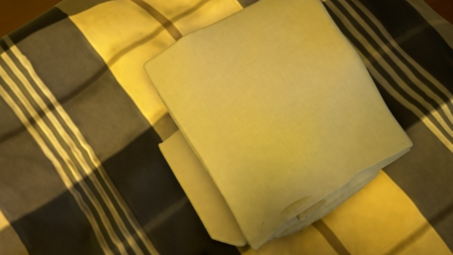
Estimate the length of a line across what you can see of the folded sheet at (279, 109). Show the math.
True size ~ 20.5 cm
Endpoints: (224, 18), (338, 206)
Apparent size = sqrt((338 - 224)**2 + (206 - 18)**2) = 220 px
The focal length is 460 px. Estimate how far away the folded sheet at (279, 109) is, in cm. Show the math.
Distance from the camera = focal length * true size / apparent size = 460 * 20.5 / 220 = 42.9 cm
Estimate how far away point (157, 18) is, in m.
0.462
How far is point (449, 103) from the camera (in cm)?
43.2
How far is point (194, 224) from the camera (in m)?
0.427
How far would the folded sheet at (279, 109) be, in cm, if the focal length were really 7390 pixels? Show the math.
Distance from the camera = focal length * true size / apparent size = 7390 * 20.5 / 220 = 688.6 cm
